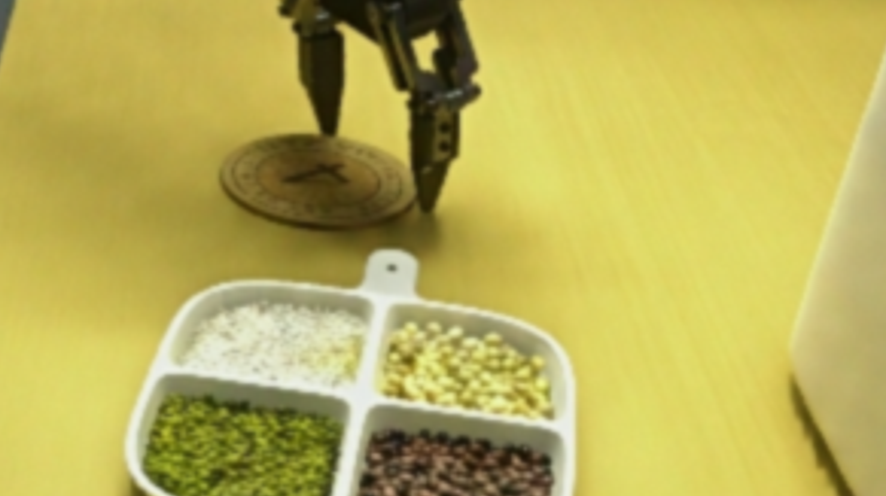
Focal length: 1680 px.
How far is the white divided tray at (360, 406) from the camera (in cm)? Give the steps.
Real span ≈ 16.7 cm
Opposite edges: (149, 371), (574, 435)
Span in pixels = sqrt((574 - 149)^2 + (435 - 371)^2) = 430 px
Depth = focal length * real span / span in pixels = 1680 * 16.7 / 430 = 65.2 cm
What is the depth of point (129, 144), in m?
0.868
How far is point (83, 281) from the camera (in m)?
0.747
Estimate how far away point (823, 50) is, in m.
1.081
